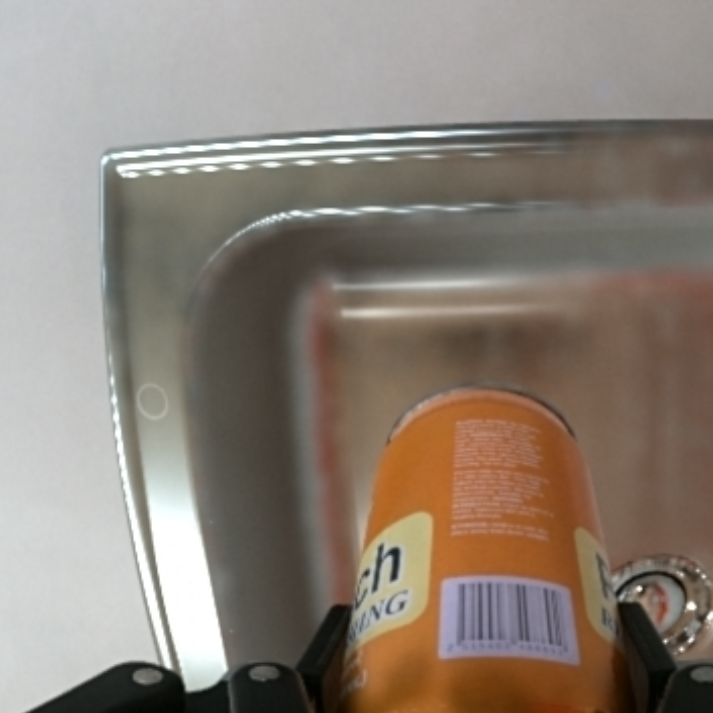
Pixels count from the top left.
Question: How much distance separates the camera from the point at (542, 380)? Answer in cm.
Answer: 31.2 cm

Question: Along the optical axis, what's the offset from the point at (540, 9) to the point at (108, 384)? Answer in cm.
Answer: 4.7 cm

Question: Is distance camera to the point at (354, 558) smaller than 17 cm? True or false?
Answer: false

Question: The point at (41, 132) — depth? Answer in cm.
Answer: 22.1 cm

Question: I'd like the distance from the camera to the point at (419, 47). Answer in cm.
Answer: 19.2 cm

Question: How far away from the viewer does the point at (647, 330) sit? Answer in cm.
Answer: 29.8 cm

Question: Between the point at (542, 380) and the point at (354, 558), how far is it? Answer in cm.
Answer: 13.4 cm

Question: What distance separates the point at (108, 384) from the point at (419, 47)? Answer in cm.
Answer: 15.5 cm

